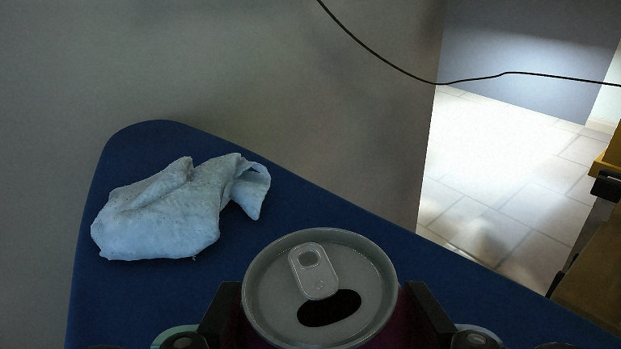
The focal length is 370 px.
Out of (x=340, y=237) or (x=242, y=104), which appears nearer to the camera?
(x=340, y=237)

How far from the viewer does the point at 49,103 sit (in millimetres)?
441

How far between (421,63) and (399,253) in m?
0.690

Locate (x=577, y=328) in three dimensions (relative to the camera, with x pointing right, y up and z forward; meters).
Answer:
(0.180, -0.104, 0.251)

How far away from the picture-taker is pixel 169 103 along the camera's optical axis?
0.533 m

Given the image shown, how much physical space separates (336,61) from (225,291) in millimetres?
636

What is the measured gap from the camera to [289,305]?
12.2 cm

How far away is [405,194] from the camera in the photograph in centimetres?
110.6

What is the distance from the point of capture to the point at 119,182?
0.395 m

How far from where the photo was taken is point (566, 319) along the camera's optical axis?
257mm

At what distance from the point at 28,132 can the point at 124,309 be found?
0.989ft

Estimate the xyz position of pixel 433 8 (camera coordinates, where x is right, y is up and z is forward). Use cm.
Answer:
(27.4, 36.9, 82.8)

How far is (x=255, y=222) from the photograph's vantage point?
1.116 ft

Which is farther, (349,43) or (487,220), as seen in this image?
(487,220)

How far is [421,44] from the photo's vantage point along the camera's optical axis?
855mm

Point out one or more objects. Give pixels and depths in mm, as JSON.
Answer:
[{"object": "light blue cloth", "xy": [185, 208], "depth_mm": 287}]

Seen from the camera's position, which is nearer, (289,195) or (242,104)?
(289,195)

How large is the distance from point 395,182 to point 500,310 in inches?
31.00
